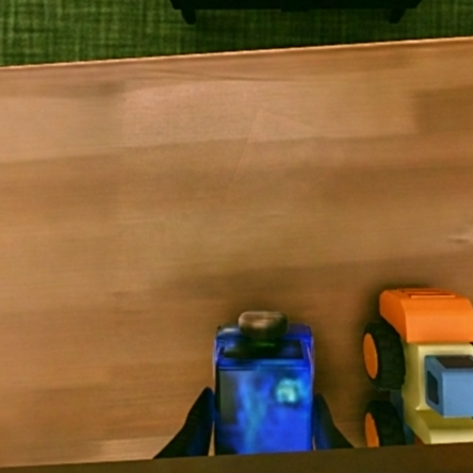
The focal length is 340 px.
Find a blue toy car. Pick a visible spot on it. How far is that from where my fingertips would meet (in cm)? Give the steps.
Where the fingertips would meet: at (263, 398), depth ≈ 17.4 cm
Blue toy car: at (261, 421), depth ≈ 14.1 cm
Forward = object depth − fingertip depth = 14.1 − 17.4 = -3.3 cm
Right of the fingertips ≈ -0.1 cm
Down from the fingertips ≈ -0.8 cm
Distance = √(forward² + right² + down²) = √((-3.3)² + (-0.1)² + (-0.8)²) = 3.4 cm
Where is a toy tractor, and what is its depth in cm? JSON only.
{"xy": [426, 330], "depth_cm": 16.1}
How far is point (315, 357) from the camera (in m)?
0.201
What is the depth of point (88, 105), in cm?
20.5
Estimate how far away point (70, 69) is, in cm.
20.5
